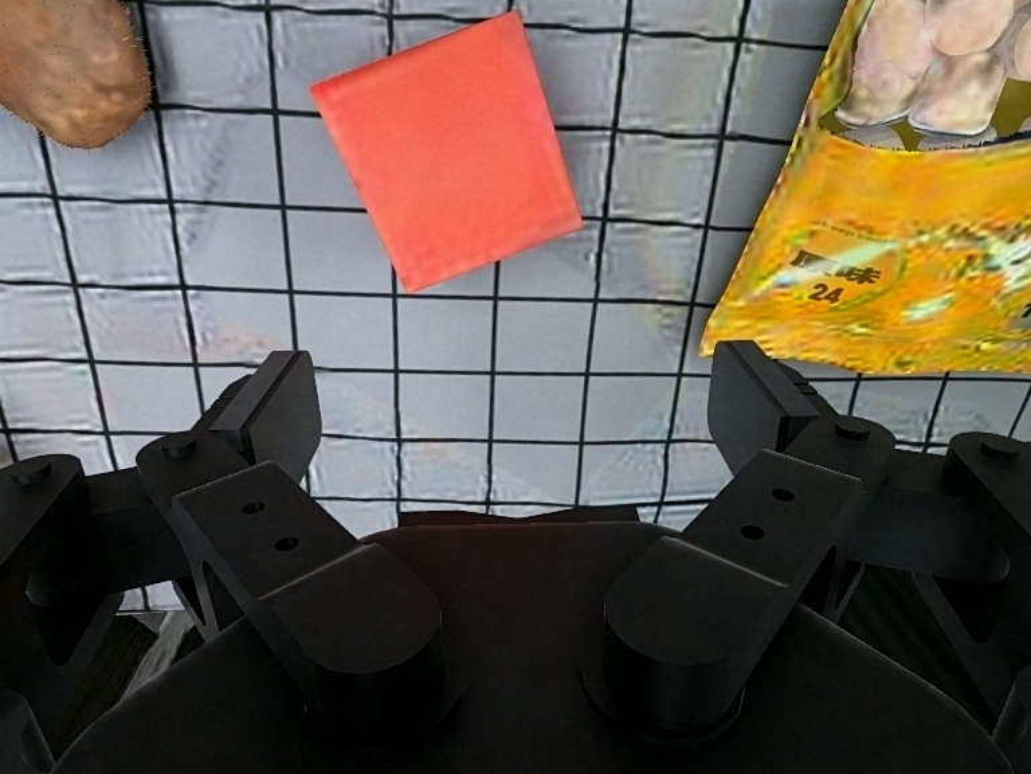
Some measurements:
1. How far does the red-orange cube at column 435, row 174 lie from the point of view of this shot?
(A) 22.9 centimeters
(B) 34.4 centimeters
A
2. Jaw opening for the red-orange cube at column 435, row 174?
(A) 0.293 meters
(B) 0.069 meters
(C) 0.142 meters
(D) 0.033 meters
B
